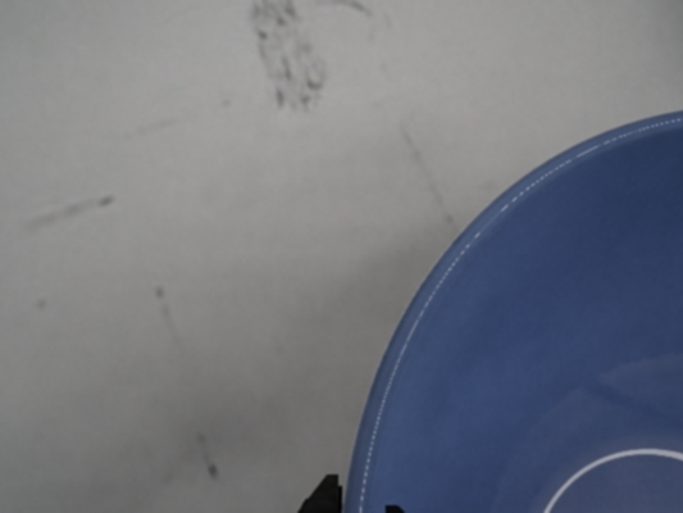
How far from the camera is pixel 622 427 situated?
170 mm

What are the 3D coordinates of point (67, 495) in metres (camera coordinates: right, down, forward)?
(-0.073, 0.064, 0.251)

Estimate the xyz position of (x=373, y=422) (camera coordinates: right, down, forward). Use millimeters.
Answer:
(4, 19, 107)

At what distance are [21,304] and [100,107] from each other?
6.6 centimetres

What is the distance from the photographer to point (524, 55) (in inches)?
12.68

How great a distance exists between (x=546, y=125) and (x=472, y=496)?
184 mm

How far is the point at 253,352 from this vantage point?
27.2 cm

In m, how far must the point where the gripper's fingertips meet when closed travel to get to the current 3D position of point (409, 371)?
0.022

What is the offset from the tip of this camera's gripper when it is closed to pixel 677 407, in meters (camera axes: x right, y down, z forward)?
(0.059, -0.008, 0.054)

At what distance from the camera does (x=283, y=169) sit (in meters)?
0.293

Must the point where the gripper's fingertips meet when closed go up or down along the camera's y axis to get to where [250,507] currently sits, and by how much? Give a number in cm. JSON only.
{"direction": "down", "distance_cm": 3.3}

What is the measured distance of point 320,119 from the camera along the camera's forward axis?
0.986ft

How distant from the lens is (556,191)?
0.128 metres

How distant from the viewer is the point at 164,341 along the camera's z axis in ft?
0.881

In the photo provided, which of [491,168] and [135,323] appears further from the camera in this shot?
[491,168]

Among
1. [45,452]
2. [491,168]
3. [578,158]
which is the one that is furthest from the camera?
[491,168]

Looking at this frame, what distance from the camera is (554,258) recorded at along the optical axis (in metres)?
0.147

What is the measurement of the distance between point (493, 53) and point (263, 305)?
0.121m

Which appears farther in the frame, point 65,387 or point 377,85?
point 377,85

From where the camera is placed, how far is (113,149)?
28.5 centimetres

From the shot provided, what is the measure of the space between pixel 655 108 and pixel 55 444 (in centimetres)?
22.3

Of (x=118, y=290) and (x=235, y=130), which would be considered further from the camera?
(x=235, y=130)

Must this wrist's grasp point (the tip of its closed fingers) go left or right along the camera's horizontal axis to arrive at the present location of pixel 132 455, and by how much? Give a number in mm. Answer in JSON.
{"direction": "left", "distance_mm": 60}

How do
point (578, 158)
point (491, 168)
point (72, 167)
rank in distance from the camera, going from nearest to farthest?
1. point (578, 158)
2. point (72, 167)
3. point (491, 168)

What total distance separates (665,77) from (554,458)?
205 millimetres

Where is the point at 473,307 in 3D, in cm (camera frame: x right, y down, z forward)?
(2.0, 0.7, 13.9)

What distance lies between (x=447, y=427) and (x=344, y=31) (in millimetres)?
193
